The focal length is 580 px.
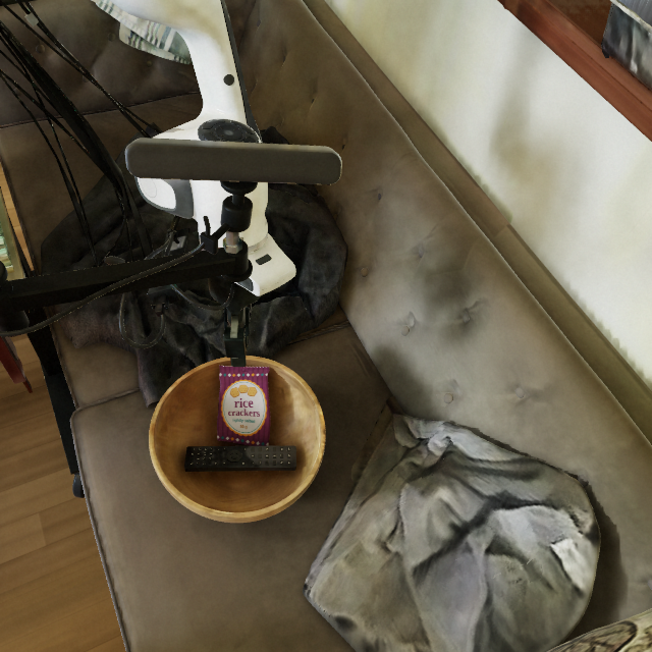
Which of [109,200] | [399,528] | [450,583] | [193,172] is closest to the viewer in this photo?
[193,172]

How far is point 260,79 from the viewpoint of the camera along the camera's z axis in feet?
4.815

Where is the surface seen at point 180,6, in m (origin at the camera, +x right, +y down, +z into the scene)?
(-0.150, -0.330, 0.601)

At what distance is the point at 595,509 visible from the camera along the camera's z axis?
33.64 inches

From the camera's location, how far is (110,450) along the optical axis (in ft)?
3.297

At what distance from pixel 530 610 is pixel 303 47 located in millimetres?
1188

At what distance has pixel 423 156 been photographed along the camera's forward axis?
116.4 centimetres

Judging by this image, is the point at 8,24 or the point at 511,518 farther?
the point at 8,24

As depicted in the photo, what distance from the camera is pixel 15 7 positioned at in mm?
1241

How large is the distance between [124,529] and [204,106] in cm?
66.2

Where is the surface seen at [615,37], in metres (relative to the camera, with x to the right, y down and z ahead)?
(0.355, -0.353, 0.712)

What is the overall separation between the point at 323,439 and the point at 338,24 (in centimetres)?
101.7

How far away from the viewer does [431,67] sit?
1.169 metres

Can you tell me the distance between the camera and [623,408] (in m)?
0.882

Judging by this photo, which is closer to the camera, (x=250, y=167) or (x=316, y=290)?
(x=250, y=167)

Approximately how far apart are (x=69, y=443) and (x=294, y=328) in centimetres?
60.1

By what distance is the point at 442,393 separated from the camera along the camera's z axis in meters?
1.079
